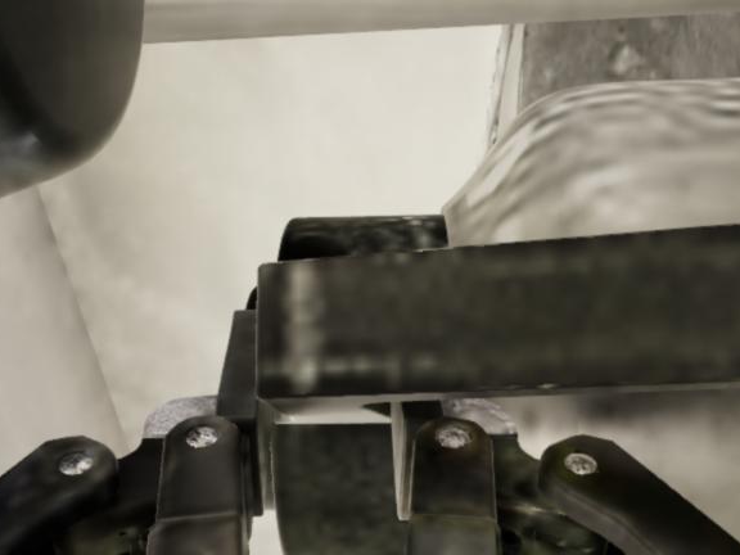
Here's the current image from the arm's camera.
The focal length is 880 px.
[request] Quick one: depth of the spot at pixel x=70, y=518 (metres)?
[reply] around 0.122 metres
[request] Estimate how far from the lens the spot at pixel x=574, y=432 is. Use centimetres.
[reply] around 16.8 centimetres
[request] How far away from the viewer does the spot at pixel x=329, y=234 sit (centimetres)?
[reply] around 22.1 centimetres
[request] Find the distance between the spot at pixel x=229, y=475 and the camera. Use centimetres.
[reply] around 12.6 centimetres
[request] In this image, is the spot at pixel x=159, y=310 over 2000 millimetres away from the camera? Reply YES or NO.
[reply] NO
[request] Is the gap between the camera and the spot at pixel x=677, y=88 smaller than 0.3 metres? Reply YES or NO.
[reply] YES
